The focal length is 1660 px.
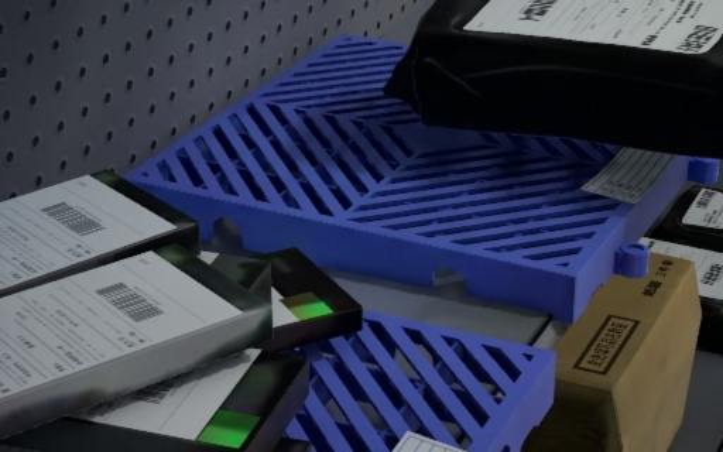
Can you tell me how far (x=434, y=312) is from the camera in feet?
3.042

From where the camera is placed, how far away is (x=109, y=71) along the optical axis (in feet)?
3.282

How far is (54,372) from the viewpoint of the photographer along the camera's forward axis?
2.154 feet

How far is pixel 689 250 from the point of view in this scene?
184.1 cm

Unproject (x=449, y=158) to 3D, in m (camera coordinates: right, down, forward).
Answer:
(0.056, -0.043, 1.051)

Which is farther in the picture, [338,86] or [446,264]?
[338,86]

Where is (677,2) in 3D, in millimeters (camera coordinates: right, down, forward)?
(196, -139, 1027)

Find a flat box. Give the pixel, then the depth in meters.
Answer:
(93, 356), 0.667 meters

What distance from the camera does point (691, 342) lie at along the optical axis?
155.6cm

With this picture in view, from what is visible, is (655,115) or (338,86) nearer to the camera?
(655,115)

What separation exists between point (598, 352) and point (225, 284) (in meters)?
0.730

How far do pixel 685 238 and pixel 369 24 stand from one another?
2.273 feet

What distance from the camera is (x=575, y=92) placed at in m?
0.976

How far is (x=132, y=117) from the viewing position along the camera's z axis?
1.036 meters

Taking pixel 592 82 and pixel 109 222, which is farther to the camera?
pixel 592 82

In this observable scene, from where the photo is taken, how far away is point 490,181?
102.0cm

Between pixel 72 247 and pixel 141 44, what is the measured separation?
0.299 metres

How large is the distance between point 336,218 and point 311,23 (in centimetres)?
31.3
